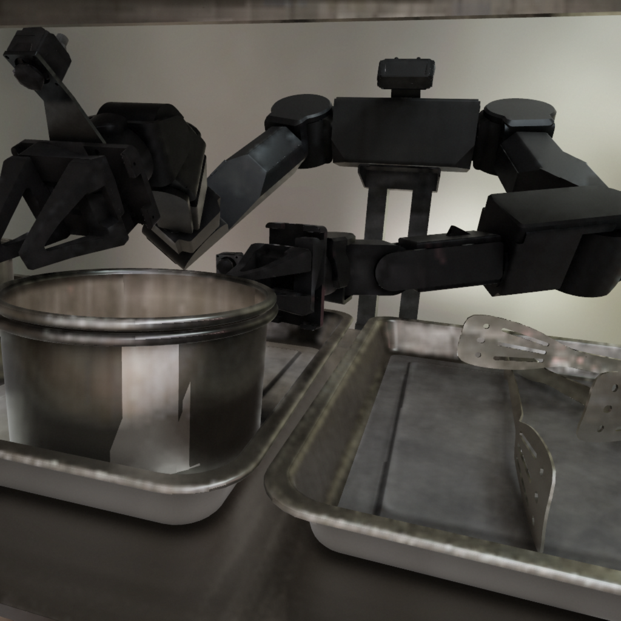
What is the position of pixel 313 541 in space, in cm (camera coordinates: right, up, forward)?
(0.2, -11.7, 23.8)

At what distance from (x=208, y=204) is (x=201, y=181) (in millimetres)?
102

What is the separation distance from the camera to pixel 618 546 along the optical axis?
0.803 ft

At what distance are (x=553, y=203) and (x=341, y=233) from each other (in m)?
0.246

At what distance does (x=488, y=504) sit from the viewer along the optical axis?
0.273 meters

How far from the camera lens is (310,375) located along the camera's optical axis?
13.75 inches

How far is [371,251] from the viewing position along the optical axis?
1.691ft

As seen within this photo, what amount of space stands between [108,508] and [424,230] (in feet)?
2.902

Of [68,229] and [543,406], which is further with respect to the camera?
[543,406]

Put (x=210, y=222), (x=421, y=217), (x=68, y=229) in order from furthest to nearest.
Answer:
(x=421, y=217) > (x=210, y=222) > (x=68, y=229)

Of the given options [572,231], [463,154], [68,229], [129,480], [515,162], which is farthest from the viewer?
[463,154]

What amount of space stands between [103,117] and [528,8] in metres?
0.476

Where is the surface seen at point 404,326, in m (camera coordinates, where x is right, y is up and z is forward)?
(0.111, -0.019, 0.557)

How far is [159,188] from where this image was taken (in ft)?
1.502

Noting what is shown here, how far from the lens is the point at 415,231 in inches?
39.85

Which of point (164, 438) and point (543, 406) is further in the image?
point (543, 406)

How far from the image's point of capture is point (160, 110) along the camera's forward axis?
0.401m

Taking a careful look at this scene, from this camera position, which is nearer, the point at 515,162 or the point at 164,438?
the point at 164,438

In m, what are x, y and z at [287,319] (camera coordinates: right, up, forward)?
(-0.024, -0.010, 0.487)

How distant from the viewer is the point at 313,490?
252 millimetres

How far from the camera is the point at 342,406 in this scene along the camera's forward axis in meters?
0.338

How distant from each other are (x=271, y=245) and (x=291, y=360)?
12.7cm

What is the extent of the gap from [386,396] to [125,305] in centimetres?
23.7
